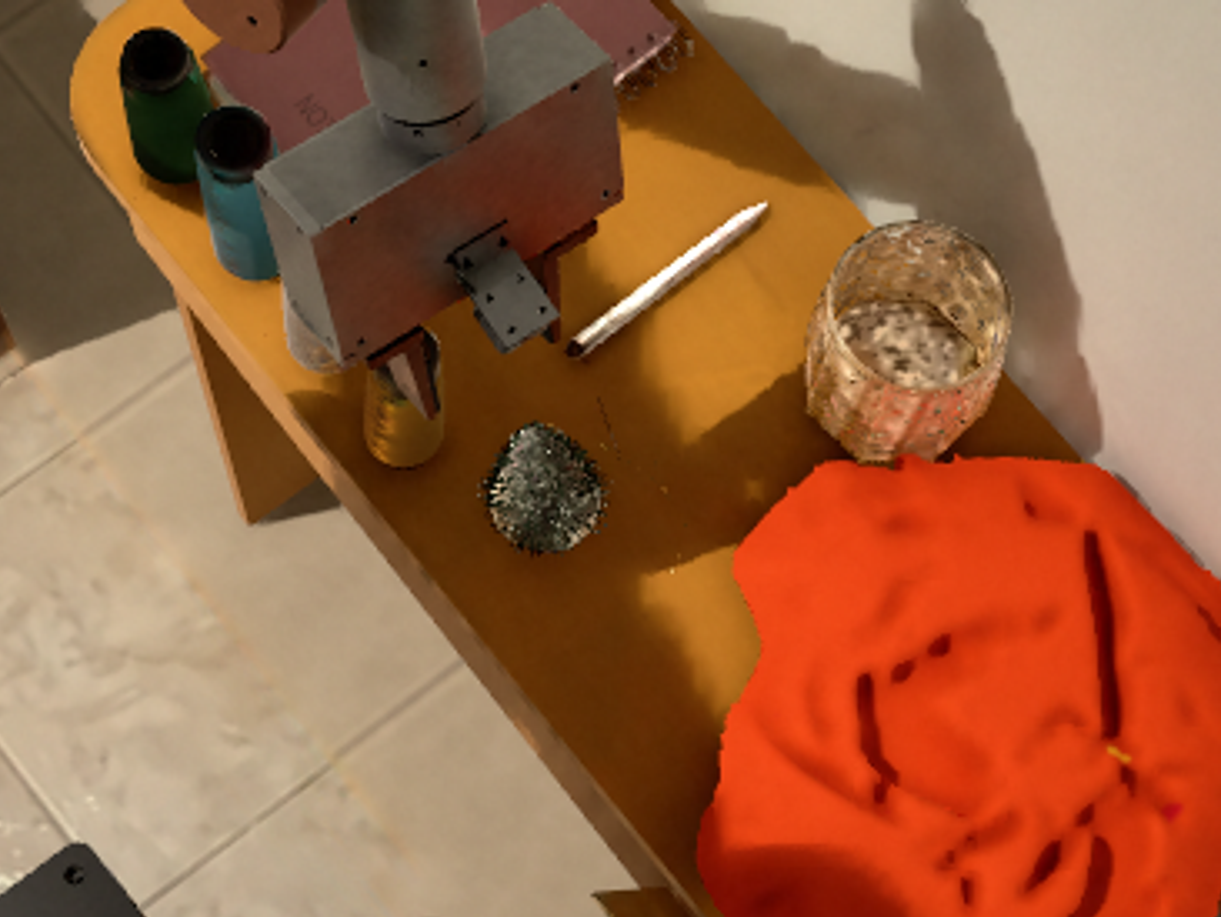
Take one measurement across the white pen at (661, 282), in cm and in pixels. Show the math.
True span ≈ 12.5 cm
Edges: (583, 343), (766, 203)
Span in pixels = √((766 − 583)² + (343 − 203)²) = 230 px
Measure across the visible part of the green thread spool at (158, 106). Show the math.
True span ≈ 4.2 cm
Edges: (127, 113), (209, 97)
Span in pixels = √((209 − 127)² + (113 − 97)²) = 84 px
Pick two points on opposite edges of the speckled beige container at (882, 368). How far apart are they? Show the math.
True span ≈ 9.8 cm
Edges: (803, 341), (1007, 341)
Span in pixels = 1007 − 803 = 204 px
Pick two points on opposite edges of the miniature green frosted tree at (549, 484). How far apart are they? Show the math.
True span ≈ 6.0 cm
Edges: (502, 533), (586, 448)
Span in pixels = √((586 − 502)² + (533 − 448)²) = 120 px
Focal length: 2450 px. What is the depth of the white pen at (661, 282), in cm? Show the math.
Depth = focal length × true span ÷ span in pixels = 2450 × 12.5 ÷ 230 = 133.2 cm
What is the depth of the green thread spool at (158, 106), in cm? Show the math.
Depth = focal length × true span ÷ span in pixels = 2450 × 4.2 ÷ 84 = 122.5 cm
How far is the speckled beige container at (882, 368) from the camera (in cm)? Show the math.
Depth = focal length × true span ÷ span in pixels = 2450 × 9.8 ÷ 204 = 117.7 cm
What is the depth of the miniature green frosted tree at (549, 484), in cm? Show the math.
Depth = focal length × true span ÷ span in pixels = 2450 × 6.0 ÷ 120 = 122.5 cm
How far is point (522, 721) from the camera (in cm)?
130.2
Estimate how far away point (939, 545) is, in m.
1.170
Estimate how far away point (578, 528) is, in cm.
117.5
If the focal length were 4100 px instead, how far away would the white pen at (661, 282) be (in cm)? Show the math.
Depth = focal length × true span ÷ span in pixels = 4100 × 12.5 ÷ 230 = 222.8 cm
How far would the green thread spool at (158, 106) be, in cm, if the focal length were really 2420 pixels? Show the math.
Depth = focal length × true span ÷ span in pixels = 2420 × 4.2 ÷ 84 = 121.0 cm
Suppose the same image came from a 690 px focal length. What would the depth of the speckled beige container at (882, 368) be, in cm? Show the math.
Depth = focal length × true span ÷ span in pixels = 690 × 9.8 ÷ 204 = 33.1 cm
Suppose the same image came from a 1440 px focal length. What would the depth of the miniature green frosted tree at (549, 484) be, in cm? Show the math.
Depth = focal length × true span ÷ span in pixels = 1440 × 6.0 ÷ 120 = 72.0 cm
